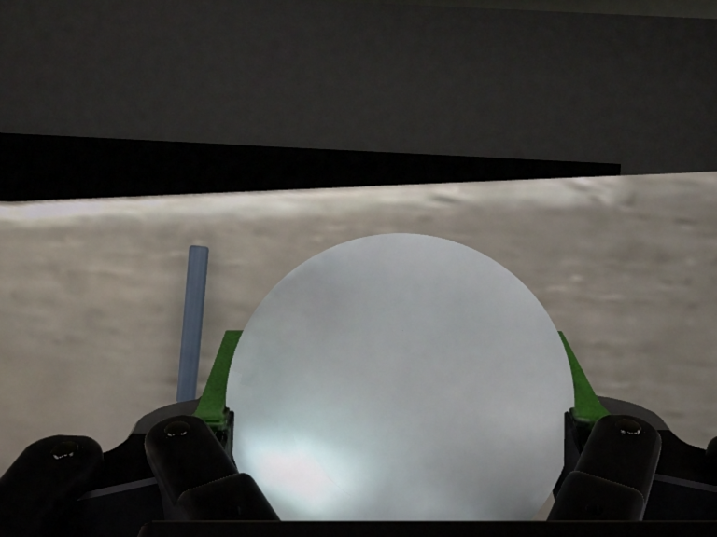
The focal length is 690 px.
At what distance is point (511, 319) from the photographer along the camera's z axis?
134 mm

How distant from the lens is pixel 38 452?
4.73 inches

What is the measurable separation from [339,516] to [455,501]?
0.023 m

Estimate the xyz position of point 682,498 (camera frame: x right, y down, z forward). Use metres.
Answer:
(0.057, 0.040, 0.121)

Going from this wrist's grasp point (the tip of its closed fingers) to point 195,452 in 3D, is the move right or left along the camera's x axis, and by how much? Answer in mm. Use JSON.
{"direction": "left", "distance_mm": 36}

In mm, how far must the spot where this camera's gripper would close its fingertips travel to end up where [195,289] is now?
84

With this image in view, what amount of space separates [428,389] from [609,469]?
0.112 feet

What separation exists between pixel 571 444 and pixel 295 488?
0.054 metres

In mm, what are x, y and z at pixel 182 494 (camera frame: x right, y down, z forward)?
(-27, 35, 106)

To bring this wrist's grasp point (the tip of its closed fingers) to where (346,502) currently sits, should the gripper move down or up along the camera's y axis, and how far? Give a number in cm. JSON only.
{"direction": "down", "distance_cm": 2.2}

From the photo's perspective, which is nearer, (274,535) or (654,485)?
(274,535)

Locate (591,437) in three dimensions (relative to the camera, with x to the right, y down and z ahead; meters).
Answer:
(0.042, 0.031, 0.125)

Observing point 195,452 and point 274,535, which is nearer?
point 274,535

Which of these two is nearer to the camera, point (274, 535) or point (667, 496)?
point (274, 535)

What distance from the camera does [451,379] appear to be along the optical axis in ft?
0.430

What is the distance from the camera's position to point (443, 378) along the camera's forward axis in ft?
0.430

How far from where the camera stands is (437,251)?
0.135m

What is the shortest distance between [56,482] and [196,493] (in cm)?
2.6

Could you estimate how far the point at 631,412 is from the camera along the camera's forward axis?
14.0 centimetres

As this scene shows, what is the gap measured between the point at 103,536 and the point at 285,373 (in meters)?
0.043

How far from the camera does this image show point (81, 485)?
11.6cm

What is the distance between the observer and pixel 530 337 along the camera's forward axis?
0.135 metres

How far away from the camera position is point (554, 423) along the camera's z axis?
136 millimetres

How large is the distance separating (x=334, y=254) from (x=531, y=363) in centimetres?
4.4

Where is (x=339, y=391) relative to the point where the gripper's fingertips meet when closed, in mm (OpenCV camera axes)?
(-12, 0, -48)
